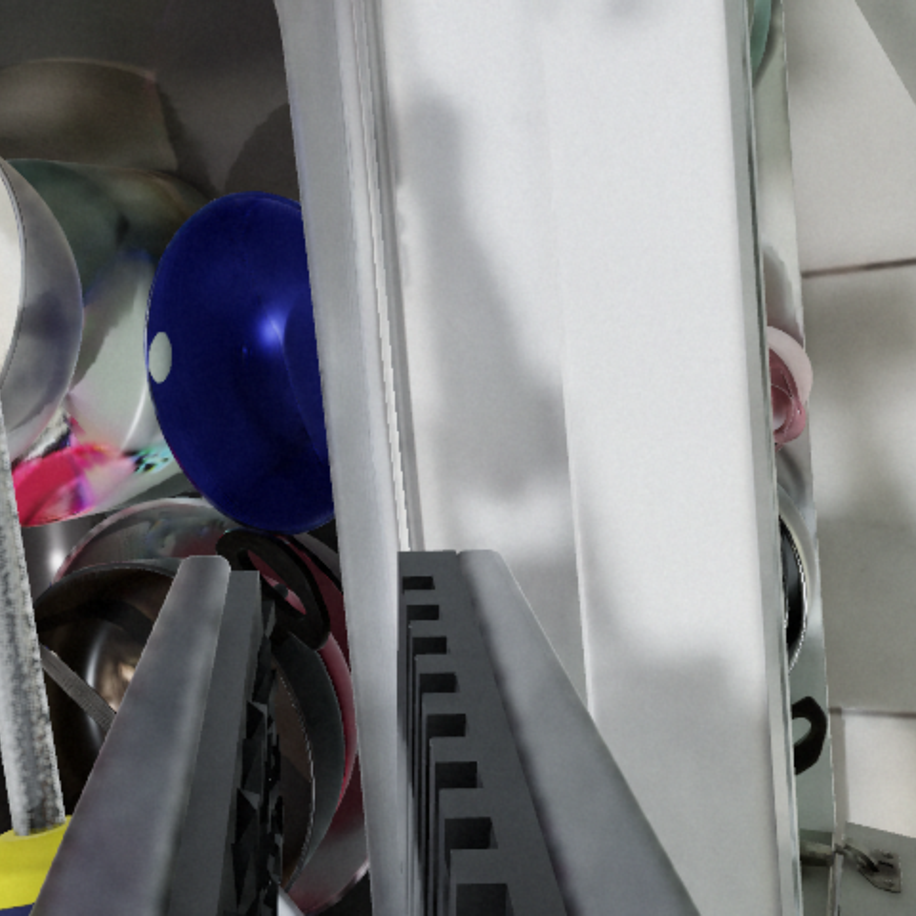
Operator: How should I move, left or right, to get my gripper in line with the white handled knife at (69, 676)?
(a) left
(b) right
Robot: (a)
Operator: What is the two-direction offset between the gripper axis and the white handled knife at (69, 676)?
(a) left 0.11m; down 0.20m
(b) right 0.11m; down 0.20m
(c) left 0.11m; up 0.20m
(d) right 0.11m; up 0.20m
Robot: (a)
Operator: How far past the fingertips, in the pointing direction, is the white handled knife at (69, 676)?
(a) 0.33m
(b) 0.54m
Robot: (a)
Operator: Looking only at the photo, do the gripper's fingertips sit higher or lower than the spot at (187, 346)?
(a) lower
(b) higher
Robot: (a)
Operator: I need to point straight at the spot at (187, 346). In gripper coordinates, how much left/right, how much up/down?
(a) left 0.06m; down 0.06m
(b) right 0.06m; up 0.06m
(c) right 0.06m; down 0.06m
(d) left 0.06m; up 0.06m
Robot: (a)
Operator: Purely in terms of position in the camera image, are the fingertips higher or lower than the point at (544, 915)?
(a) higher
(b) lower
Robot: (a)
